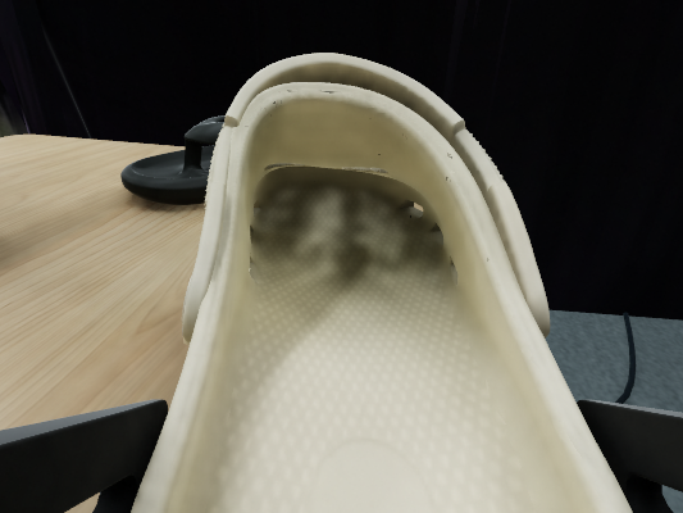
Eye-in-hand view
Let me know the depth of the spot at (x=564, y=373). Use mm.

1106 millimeters

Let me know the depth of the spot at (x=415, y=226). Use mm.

219 millimeters

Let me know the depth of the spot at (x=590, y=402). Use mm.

78 millimeters

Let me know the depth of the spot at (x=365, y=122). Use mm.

135 millimeters

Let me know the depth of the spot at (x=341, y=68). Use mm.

129 millimeters

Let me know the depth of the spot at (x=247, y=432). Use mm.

93 millimeters

